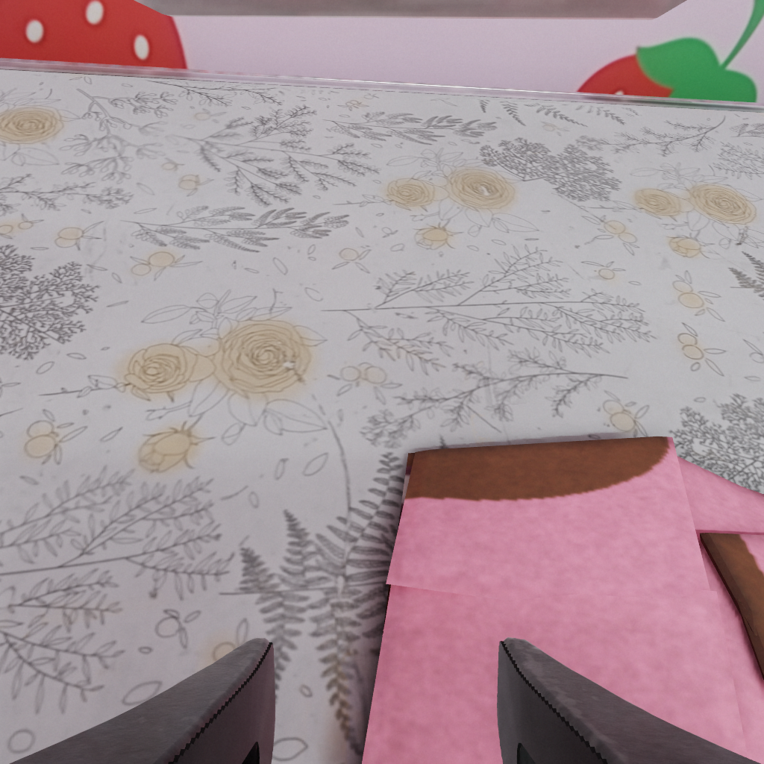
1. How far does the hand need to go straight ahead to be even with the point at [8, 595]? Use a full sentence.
Along the tool axis, the point at [8, 595] sits beyond the tool tip by 0.095 m.
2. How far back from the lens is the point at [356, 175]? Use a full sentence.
Measured from the camera, the point at [356, 175] is 0.347 m away.
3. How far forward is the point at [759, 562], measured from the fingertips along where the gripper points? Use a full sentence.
Ignoring sideways offset, the point at [759, 562] is ahead of the fingertips along the gripper's pointing direction by 0.095 m.
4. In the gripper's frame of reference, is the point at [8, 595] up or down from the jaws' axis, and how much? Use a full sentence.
The gripper's vertical error to the point at [8, 595], expressed in its own frame, is 0.037 m down.
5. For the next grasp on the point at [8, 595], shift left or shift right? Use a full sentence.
The lateral correction needed for the point at [8, 595] is to the left.
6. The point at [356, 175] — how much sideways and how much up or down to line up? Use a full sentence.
The horizontal and vertical correction to target the point at [356, 175] is 0.016 m to the left and 0.120 m up.
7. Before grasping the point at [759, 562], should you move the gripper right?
yes
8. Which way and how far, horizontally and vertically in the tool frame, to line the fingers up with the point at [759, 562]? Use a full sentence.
To line the gripper up with the point at [759, 562] in its own frame, it should move 0.115 m to the right and 0.026 m down.
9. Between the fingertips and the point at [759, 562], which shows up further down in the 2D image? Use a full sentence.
The fingertips are further down in the 2D image.
